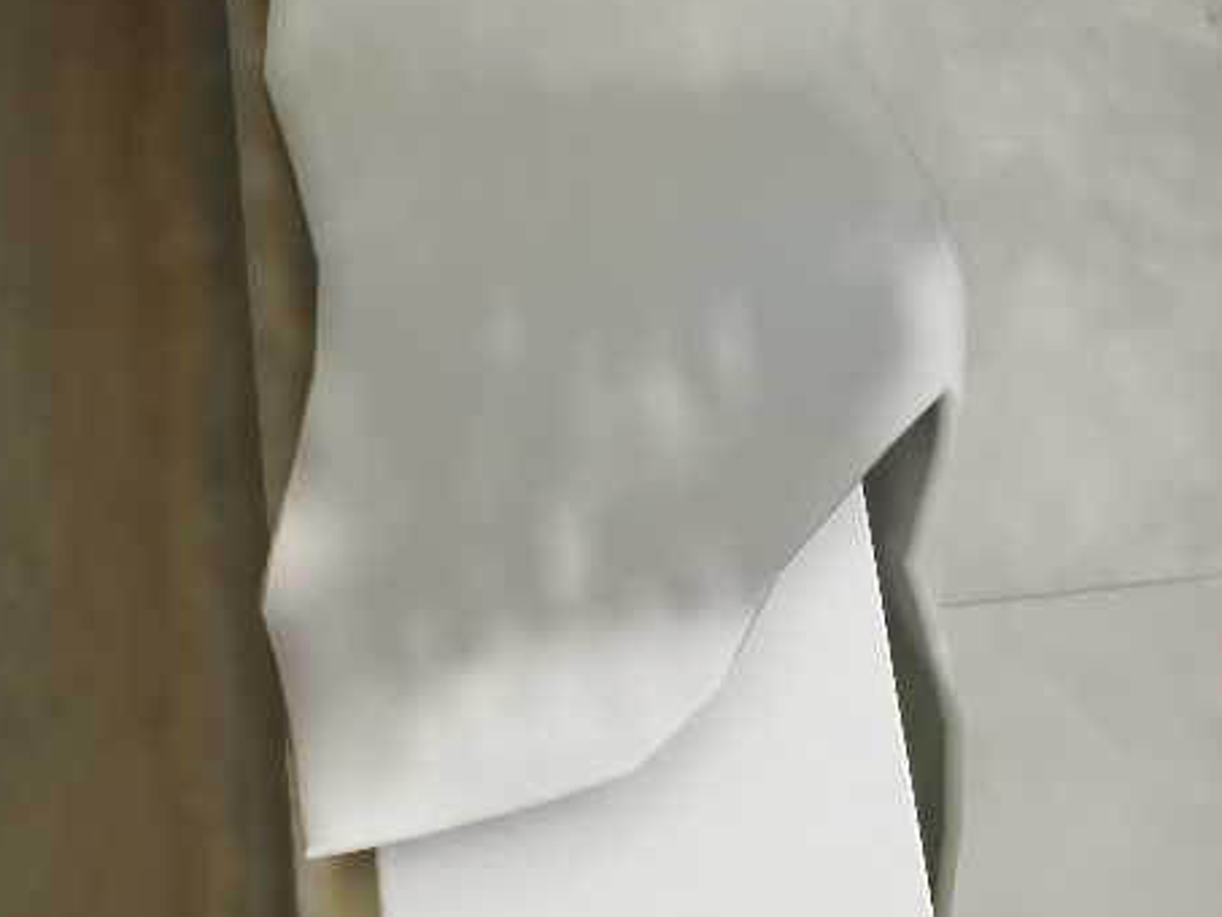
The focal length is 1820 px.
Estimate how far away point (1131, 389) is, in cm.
111.5
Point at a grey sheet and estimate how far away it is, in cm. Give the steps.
Location: (478, 157)
Edges: (310, 257), (960, 257)
Apparent size = 960 − 310 = 650 px
Real size ≈ 7.0 cm
Distance = focal length × real size ÷ apparent size = 1820 × 7.0 ÷ 650 = 19.6 cm
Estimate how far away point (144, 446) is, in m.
0.412
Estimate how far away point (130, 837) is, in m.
0.389
